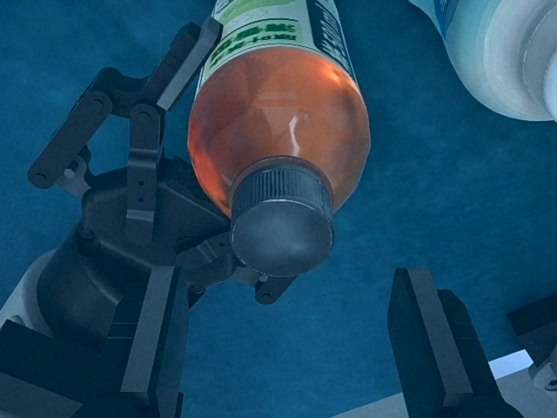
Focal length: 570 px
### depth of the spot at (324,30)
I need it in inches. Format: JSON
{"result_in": 8.7}

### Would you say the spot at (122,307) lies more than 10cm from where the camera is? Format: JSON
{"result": true}

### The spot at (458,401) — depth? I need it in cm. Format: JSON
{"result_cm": 10.7}

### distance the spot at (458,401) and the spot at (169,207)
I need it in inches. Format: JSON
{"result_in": 7.1}

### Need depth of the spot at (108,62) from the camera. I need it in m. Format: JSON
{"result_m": 0.325}

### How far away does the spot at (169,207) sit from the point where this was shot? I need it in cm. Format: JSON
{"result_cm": 26.2}

